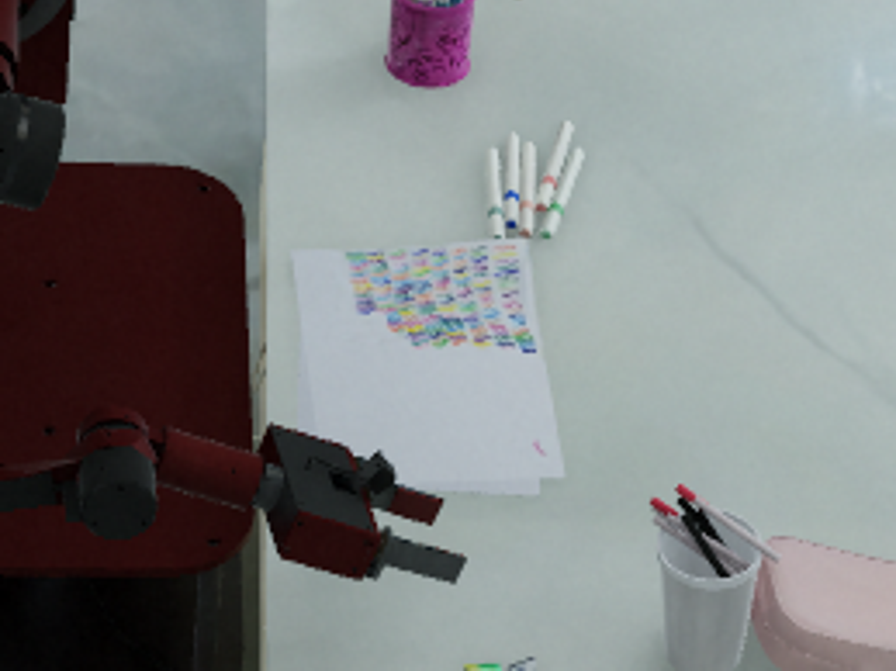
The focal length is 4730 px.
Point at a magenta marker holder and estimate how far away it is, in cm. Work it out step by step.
Location: (416, 60)
Edges: (391, 20), (473, 26)
Size in the image = √((473 - 391)² + (26 - 20)²) = 82 px
True size ≈ 7.8 cm
Depth = focal length × true size / size in the image = 4730 × 7.8 / 82 = 449.9 cm
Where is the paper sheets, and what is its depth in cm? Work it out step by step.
Location: (434, 313)
Edges: (297, 375), (545, 365)
Size in the image = √((545 - 297)² + (375 - 365)²) = 248 px
True size ≈ 22.2 cm
Depth = focal length × true size / size in the image = 4730 × 22.2 / 248 = 423.4 cm
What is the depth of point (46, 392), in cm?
426.1
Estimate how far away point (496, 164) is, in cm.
443.0
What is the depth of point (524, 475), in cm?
412.7
